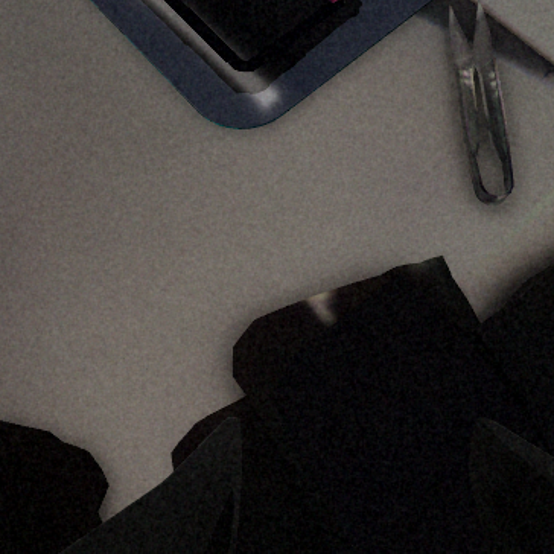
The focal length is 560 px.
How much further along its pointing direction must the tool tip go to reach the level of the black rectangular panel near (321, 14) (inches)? About 8.3 inches.
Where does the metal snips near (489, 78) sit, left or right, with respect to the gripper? Right.
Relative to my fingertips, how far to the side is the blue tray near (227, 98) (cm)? 4.7 centimeters left.
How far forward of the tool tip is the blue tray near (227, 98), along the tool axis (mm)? About 179 millimeters.
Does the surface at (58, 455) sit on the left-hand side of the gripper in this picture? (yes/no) Yes.
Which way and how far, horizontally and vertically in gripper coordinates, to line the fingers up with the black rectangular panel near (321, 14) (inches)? 0.1 inches left, 3.5 inches up.
